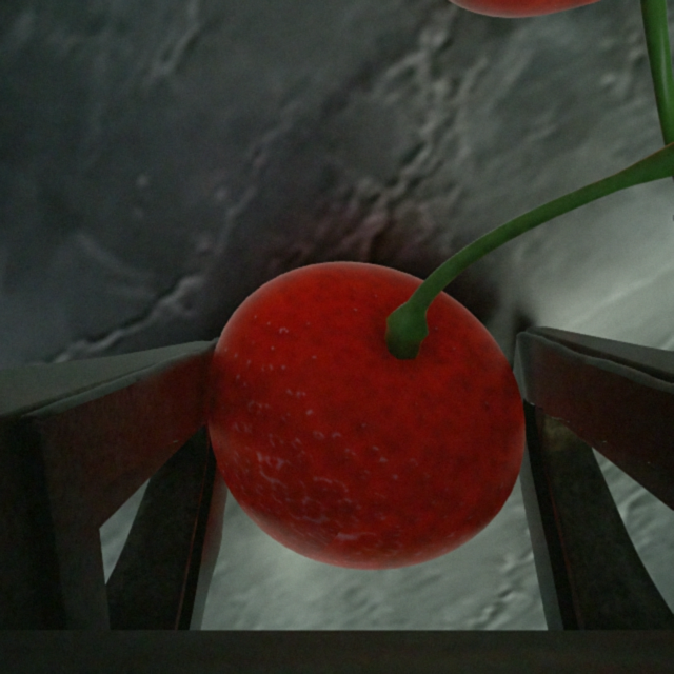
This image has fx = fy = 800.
closest to cam between the spot at pixel (x=368, y=523) and the spot at pixel (x=71, y=302)?
spot at pixel (x=368, y=523)
What distance is the spot at pixel (x=241, y=453) from the camera at, in centimetres?
8.6
Check whether the spot at pixel (x=449, y=417) lies at a greater depth than the spot at pixel (x=50, y=279).
no
In the actual world, the spot at pixel (x=566, y=136) is how far from the spot at pixel (x=241, y=453), in centimetres?
5.9
